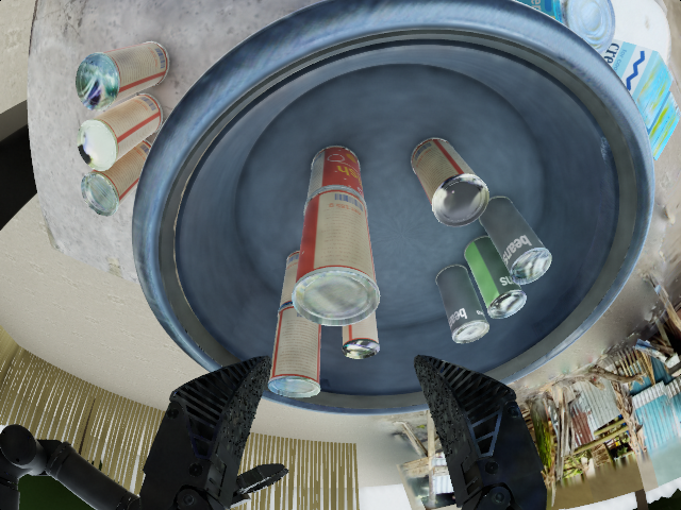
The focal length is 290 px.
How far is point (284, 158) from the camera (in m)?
0.29
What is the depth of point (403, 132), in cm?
27.1
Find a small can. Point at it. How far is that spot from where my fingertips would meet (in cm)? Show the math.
Where the fingertips would meet: pixel (342, 334), depth: about 14.7 cm
Small can: pixel (332, 215), depth: about 18.9 cm
Forward = object depth - fingertip depth = 18.9 - 14.7 = 4.2 cm
Right of the fingertips: about -0.6 cm
Down from the fingertips: about -6.7 cm
Distance = sqrt(forward^2 + right^2 + down^2) = sqrt(4.2^2 + (-0.6)^2 + (-6.7)^2) = 7.9 cm
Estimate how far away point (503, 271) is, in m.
0.31
